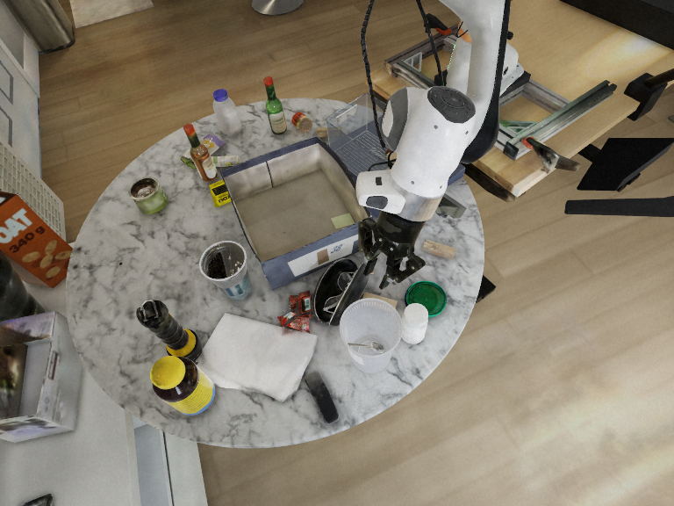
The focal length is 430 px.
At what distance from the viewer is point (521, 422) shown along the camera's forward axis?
58.96 inches

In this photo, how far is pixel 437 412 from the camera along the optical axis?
1536mm

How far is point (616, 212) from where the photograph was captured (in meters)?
1.231

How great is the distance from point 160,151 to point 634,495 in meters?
1.834

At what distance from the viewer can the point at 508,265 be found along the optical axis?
1.850 metres

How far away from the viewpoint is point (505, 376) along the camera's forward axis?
159.0 cm

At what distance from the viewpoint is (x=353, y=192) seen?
1045mm

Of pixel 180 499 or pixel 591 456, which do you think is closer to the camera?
pixel 180 499

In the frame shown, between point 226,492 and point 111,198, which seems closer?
point 111,198

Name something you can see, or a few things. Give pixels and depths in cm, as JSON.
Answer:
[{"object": "clear plastic cup", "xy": [388, 329], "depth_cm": 87.1}, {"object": "open shoe box", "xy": [283, 195], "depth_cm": 115.9}, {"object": "black case", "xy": [326, 286], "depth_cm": 97.8}, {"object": "white napkin", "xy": [229, 359], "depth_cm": 90.8}]

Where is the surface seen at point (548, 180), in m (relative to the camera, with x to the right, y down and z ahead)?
(1.037, -0.356, 2.099)

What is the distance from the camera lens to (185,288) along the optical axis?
102.1cm

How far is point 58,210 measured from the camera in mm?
1971

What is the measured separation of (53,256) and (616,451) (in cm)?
184.8

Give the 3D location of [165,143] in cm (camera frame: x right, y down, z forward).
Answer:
(-52.8, -33.6, 131.5)

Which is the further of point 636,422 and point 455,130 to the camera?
point 636,422

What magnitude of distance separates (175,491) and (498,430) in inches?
41.47

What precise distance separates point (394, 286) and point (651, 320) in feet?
4.292
